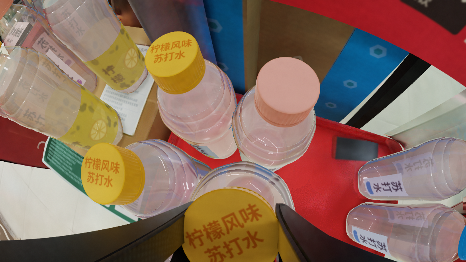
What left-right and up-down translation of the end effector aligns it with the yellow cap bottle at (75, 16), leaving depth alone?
Move the gripper 13.7 cm left and 11.0 cm up.
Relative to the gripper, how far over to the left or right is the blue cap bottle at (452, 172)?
Should be 16.5 cm right.
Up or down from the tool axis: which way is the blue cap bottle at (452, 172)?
For pointing at the blue cap bottle at (452, 172), the required vertical shift in the gripper's frame is down.
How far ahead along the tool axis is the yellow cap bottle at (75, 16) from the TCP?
5.6 cm.
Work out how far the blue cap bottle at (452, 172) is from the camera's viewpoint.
The depth is 10.5 cm.
